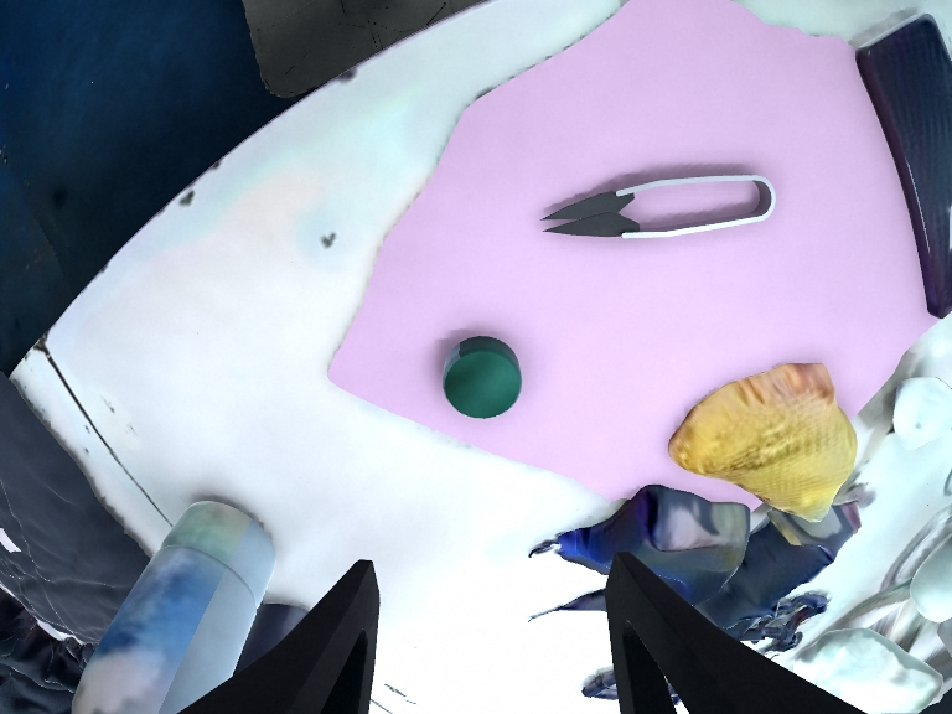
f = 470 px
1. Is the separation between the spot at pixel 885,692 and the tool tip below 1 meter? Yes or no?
Yes
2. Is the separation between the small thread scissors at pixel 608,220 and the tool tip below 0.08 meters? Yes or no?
No
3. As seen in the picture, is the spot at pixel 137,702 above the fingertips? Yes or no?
No
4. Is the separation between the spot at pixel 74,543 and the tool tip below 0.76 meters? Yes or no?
Yes
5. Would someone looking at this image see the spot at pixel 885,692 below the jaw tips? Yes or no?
Yes
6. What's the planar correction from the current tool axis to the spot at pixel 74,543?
Left 0.321 meters and down 0.156 meters
